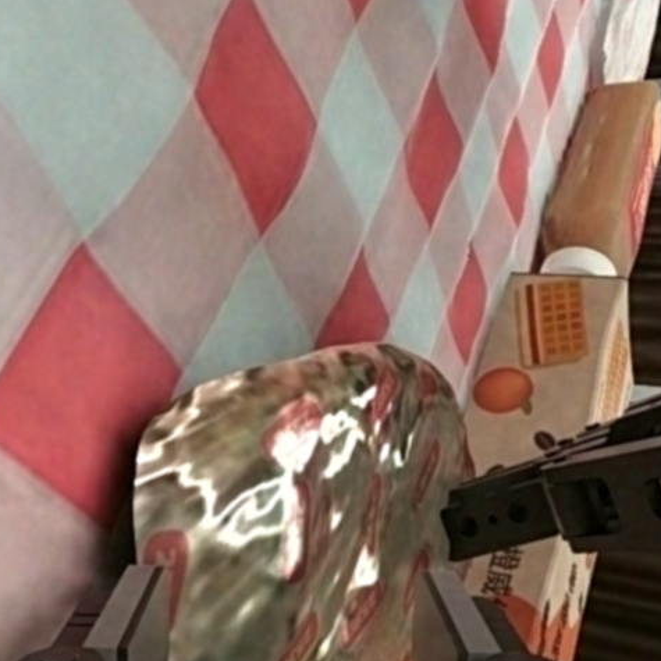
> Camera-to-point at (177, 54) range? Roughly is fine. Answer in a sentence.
The point at (177, 54) has a depth from the camera of 17 centimetres.
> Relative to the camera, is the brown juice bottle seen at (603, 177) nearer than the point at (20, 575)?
no
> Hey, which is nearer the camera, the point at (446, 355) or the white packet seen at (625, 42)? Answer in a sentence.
Of the point at (446, 355) and the white packet seen at (625, 42), nearest the camera position is the point at (446, 355).
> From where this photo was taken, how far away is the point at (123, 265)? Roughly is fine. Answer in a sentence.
The point at (123, 265) lies at roughly 16 centimetres from the camera.
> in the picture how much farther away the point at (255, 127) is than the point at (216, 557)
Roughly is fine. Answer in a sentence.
The point at (255, 127) is farther from the camera than the point at (216, 557) by 4 centimetres.
